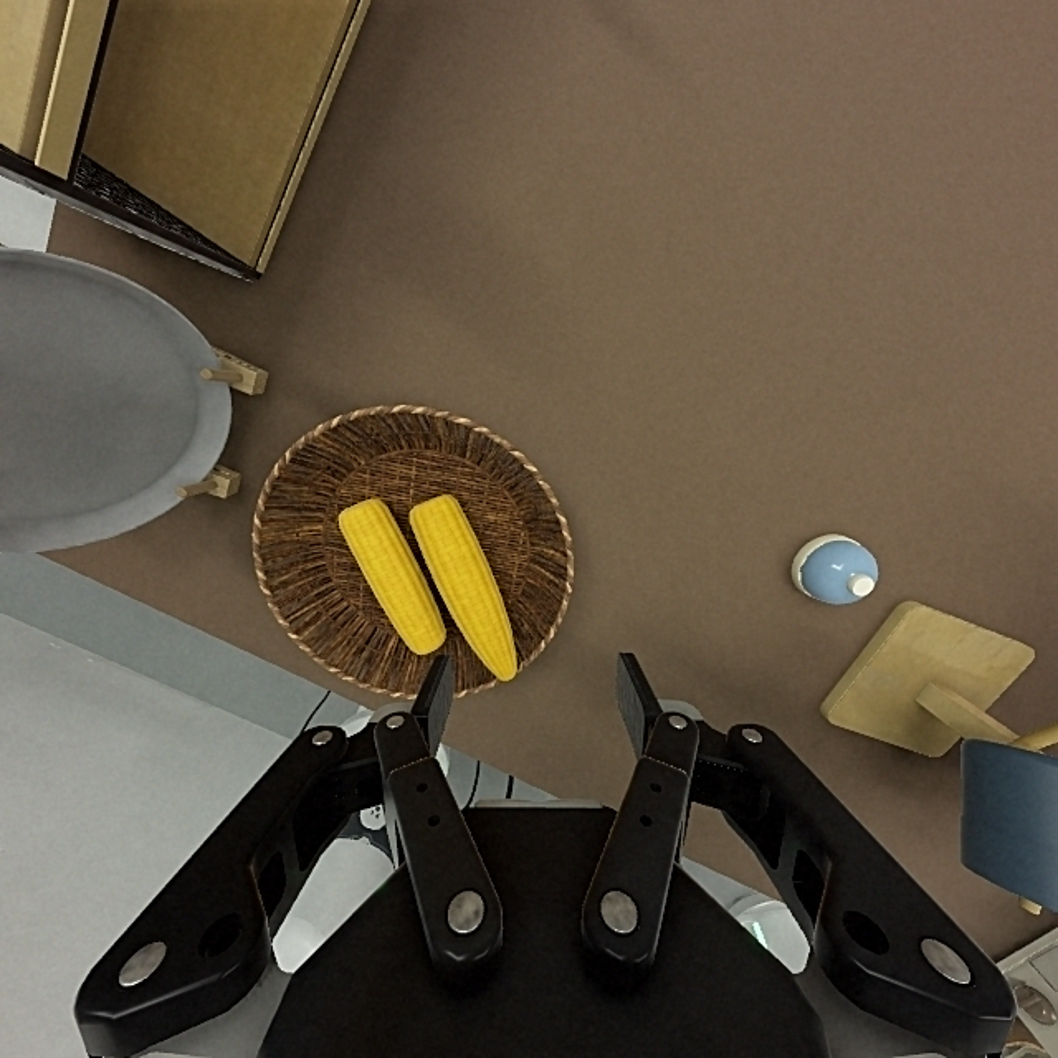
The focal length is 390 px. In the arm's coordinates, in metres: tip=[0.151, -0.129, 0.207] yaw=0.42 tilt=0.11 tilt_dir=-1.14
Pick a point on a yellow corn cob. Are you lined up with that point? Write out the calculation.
Yellow corn cob: at (463, 564)
Where the gripper would land: (530, 518)
Offset right in the picture ≈ -0.057 m
Offset up in the picture ≈ -0.022 m
Picture right, in the arm's axes = (cos(yaw), sin(yaw)) = (cos(0.42), sin(0.42)) = (0.913, 0.408)
Picture up, in the arm's axes = (-sin(yaw), cos(yaw)) = (-0.408, 0.913)
Move = offset right × picture right + offset up × picture up = -0.057 × (0.913, 0.408) + (-0.022) × (-0.408, 0.913) = (-0.043, -0.043) m
New position = tip + move = (0.151, -0.129) + (-0.043, -0.043) = (0.108, -0.172) m
Distance to move = √((-0.043)² + (-0.043)²) = 0.061 m
Lined up (within 0.02 m)? 0.061 ≥ 0.02, so no
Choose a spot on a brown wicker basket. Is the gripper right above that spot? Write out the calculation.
Brown wicker basket: at (481, 486)
Where the gripper would land: (530, 518)
Offset right in the picture ≈ -0.046 m
Offset up in the picture ≈ 0.032 m
Picture right, in the arm's axes = (cos(yaw), sin(yaw)) = (cos(0.42), sin(0.42)) = (0.913, 0.408)
Picture up, in the arm's axes = (-sin(yaw), cos(yaw)) = (-0.408, 0.913)
Move = offset right × picture right + offset up × picture up = -0.046 × (0.913, 0.408) + 0.032 × (-0.408, 0.913) = (-0.055, 0.010) m
New position = tip + move = (0.151, -0.129) + (-0.055, 0.010) = (0.096, -0.119) m
Distance to move = √((-0.055)² + 0.010²) = 0.056 m
Lined up (within 0.02 m)? 0.056 ≥ 0.02, so no
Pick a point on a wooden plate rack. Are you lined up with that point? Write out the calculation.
Wooden plate rack: at (237, 369)
Where the gripper would land: (530, 518)
Offset right in the picture ≈ -0.235 m
Offset up in the picture ≈ 0.133 m
Picture right, in the arm's axes = (cos(yaw), sin(yaw)) = (cos(0.42), sin(0.42)) = (0.913, 0.408)
Picture up, in the arm's axes = (-sin(yaw), cos(yaw)) = (-0.408, 0.913)
Move = offset right × picture right + offset up × picture up = -0.235 × (0.913, 0.408) + 0.133 × (-0.408, 0.913) = (-0.269, 0.026) m
New position = tip + move = (0.151, -0.129) + (-0.269, 0.026) = (-0.118, -0.103) m
Distance to move = √((-0.269)² + 0.026²) = 0.270 m
Lined up (within 0.02 m)? 0.270 ≥ 0.02, so no
